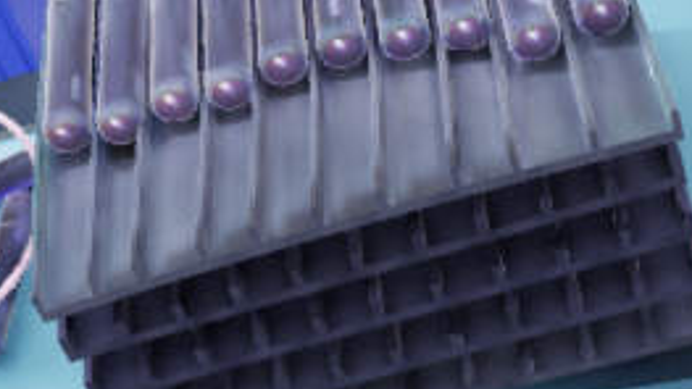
| depth reading for the purple-grey tube at column 169, row 27 | 102.8 cm |
| distance from camera to the point at column 3, row 164 | 135.1 cm |
| sensor-to-point at column 296, row 114 distance | 97.5 cm |
| the point at column 435, row 6 camera distance | 99.4 cm |
| deeper of the point at column 669, row 1 and the point at column 388, row 371 | the point at column 669, row 1 |
